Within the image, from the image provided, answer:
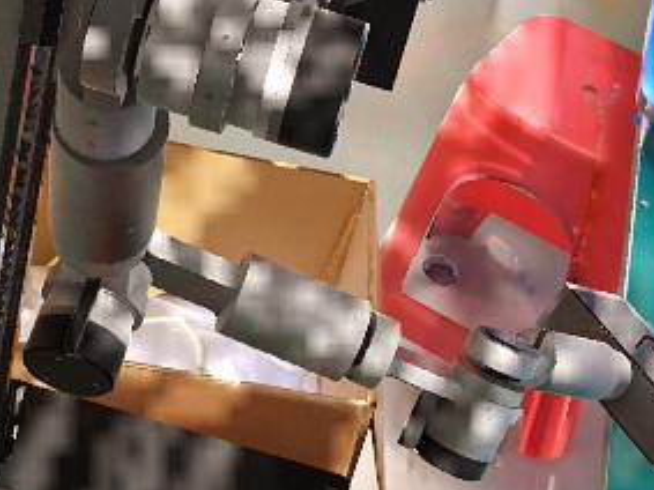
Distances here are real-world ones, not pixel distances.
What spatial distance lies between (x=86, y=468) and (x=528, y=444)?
0.802 m

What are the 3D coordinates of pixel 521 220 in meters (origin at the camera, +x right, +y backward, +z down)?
(0.278, -2.892, -0.035)

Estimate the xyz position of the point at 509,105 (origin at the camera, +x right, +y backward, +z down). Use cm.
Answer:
(22.2, -246.2, -17.0)

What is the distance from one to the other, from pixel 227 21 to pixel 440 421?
0.461 m

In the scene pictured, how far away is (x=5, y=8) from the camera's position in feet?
4.653

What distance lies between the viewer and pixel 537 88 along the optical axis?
2.503 m

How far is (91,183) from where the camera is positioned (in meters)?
1.135

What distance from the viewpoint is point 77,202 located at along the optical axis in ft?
3.802

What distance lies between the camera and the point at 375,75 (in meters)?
1.309

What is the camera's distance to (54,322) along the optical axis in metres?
1.287

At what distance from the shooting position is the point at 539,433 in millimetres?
2621

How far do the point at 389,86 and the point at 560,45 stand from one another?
1317 mm

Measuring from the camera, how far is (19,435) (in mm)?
2020

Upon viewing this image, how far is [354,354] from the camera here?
1356 mm

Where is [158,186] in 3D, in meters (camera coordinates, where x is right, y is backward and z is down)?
(-0.098, -1.174, -0.034)

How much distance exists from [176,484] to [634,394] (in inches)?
26.30
